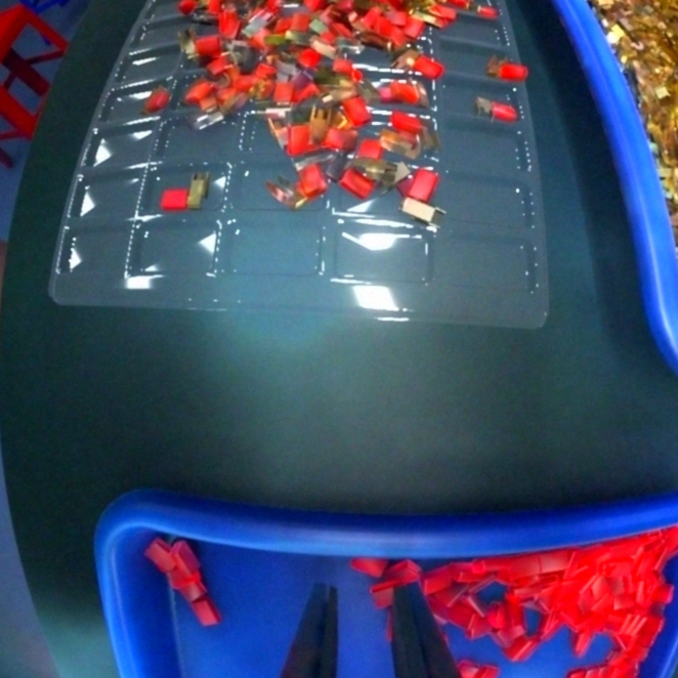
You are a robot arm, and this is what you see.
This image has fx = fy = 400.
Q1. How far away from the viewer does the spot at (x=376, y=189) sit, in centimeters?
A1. Approximately 14.0 centimeters.

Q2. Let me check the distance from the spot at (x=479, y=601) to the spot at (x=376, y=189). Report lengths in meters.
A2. About 0.153 meters, straight-line.

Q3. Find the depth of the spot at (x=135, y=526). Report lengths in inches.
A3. Approximately 4.2 inches.

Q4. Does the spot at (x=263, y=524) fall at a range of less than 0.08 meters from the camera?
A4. no

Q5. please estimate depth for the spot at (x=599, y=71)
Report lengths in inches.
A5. I'd estimate 4.3 inches.

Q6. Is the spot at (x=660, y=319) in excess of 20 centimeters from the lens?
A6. no

